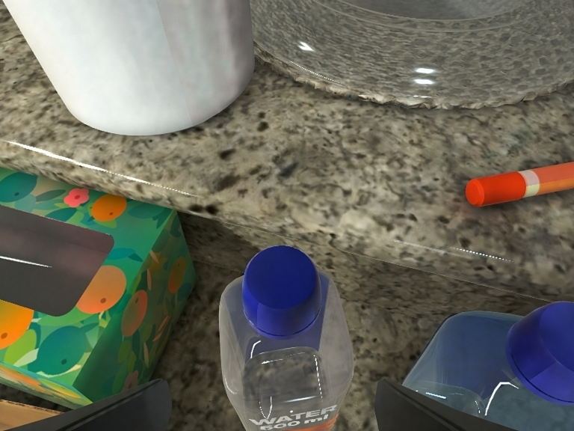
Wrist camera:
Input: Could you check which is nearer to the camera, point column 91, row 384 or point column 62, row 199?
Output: point column 91, row 384
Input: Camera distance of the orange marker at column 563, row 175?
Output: 23.5 cm
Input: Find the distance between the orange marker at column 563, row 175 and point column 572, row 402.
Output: 14.7 cm
